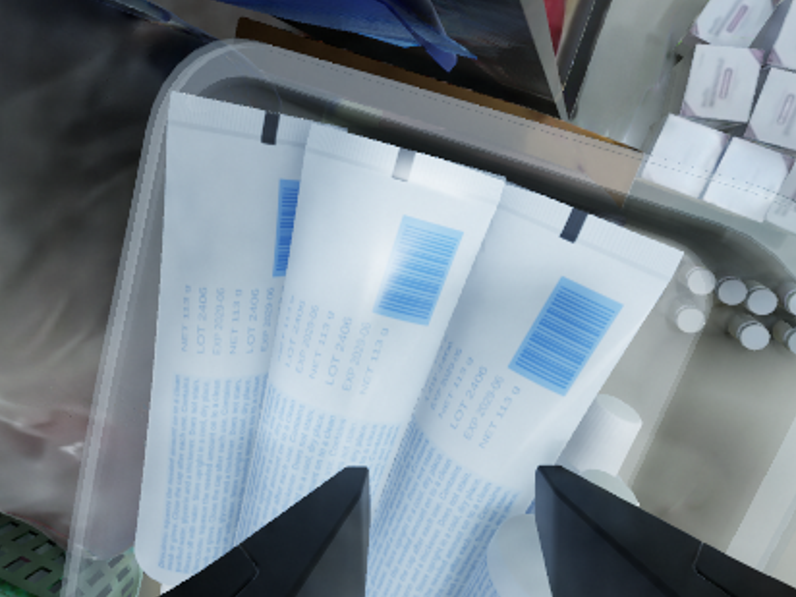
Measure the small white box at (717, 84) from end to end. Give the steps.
Real size ≈ 10.5 cm
Endpoints: (709, 123), (727, 46)
Size in pixels = √((727 - 709)² + (123 - 46)²) = 79 px
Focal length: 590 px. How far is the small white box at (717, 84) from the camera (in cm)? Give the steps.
Distance from the camera = focal length × real size / size in pixels = 590 × 10.5 / 79 = 78.4 cm
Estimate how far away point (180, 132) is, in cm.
14.7
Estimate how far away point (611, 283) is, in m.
0.15
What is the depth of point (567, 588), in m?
0.08
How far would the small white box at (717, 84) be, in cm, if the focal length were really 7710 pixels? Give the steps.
Distance from the camera = focal length × real size / size in pixels = 7710 × 10.5 / 79 = 1024.7 cm
